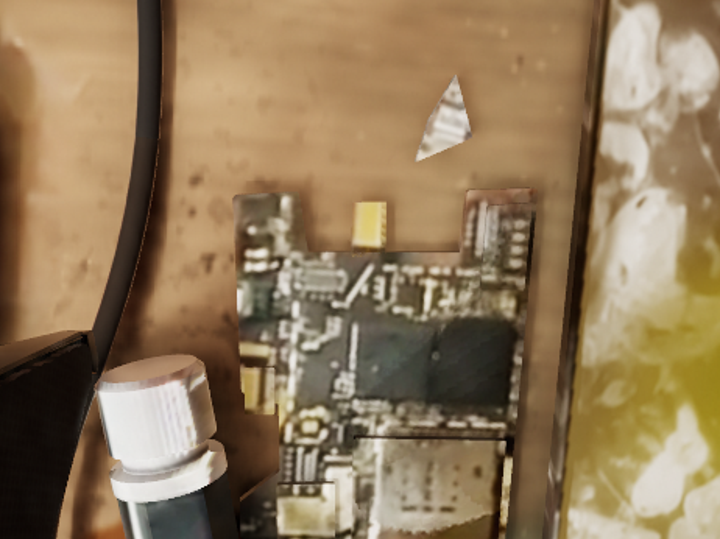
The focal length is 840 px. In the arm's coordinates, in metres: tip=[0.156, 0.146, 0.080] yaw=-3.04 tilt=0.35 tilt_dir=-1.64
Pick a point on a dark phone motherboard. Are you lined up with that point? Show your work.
Dark phone motherboard: pixel (399, 416)
Spot straight below the gripper: (399, 309)
Offset right in the image ≈ 0.001 m
Offset up in the image ≈ -0.017 m
Image right, in the arm's axes = (cos(yaw), sin(yaw)) = (cos(-3.04), sin(-3.04)) = (-0.995, -0.101)
Image up, in the arm's axes = (-sin(yaw), cos(yaw)) = (0.101, -0.995)
Move = offset right × image right + offset up × image up = 0.001 × (-0.995, -0.101) + (-0.017) × (0.101, -0.995) = (-0.003, 0.017) m
Target = tip + move = (0.156, 0.146) + (-0.003, 0.017) = (0.153, 0.163) m
Length of the move = √((-0.003)² + 0.017²) = 0.017 m
Lined up (within 0.02 m)? 0.017 < 0.02, so yes
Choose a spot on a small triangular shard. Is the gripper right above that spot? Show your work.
Small triangular shard: pixel (448, 114)
Spot straight below the gripper: (399, 309)
Offset right in the image ≈ 0.007 m
Offset up in the image ≈ 0.030 m
Image right, in the arm's axes = (cos(yaw), sin(yaw)) = (cos(-3.04), sin(-3.04)) = (-0.995, -0.101)
Image up, in the arm's axes = (-sin(yaw), cos(yaw)) = (0.101, -0.995)
Move = offset right × image right + offset up × image up = 0.007 × (-0.995, -0.101) + 0.030 × (0.101, -0.995) = (-0.004, -0.031) m
Target = tip + move = (0.156, 0.146) + (-0.004, -0.031) = (0.152, 0.115) m
Length of the move = √((-0.004)² + (-0.031)²) = 0.031 m
Lined up (within 0.02 m)? 0.031 ≥ 0.02, so no
